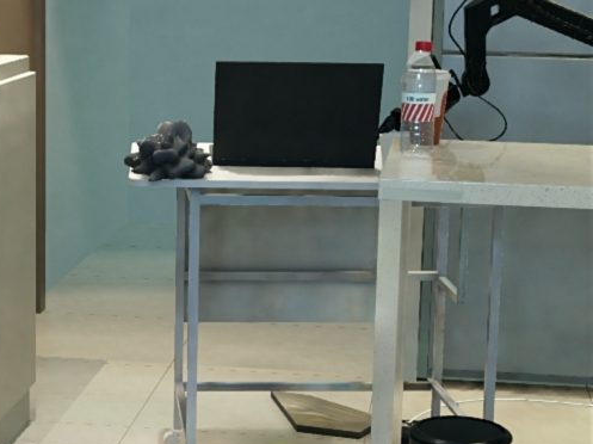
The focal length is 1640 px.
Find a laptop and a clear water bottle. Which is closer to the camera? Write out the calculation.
Laptop: at (247, 118), depth ≈ 354.0 cm
Clear water bottle: at (420, 93), depth ≈ 308.4 cm
Compare the depths: 308.4 < 354.0
Closer to the camera: clear water bottle
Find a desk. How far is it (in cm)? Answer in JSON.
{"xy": [273, 265], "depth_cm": 400.7}
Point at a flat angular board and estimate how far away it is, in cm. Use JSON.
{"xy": [304, 420], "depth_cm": 422.9}
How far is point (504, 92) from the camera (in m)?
4.49
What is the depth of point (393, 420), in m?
2.90
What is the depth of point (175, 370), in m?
4.01
